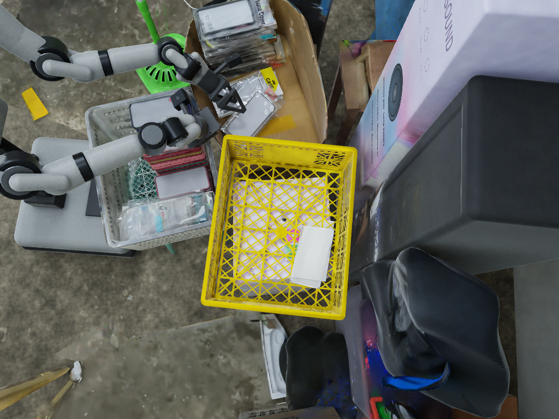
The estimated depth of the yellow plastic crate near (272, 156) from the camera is 1.17 m.
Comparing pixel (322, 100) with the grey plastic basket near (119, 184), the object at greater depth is the grey plastic basket near (119, 184).
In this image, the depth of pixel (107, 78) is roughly 2.23 m.
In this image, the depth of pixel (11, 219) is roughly 2.07 m.
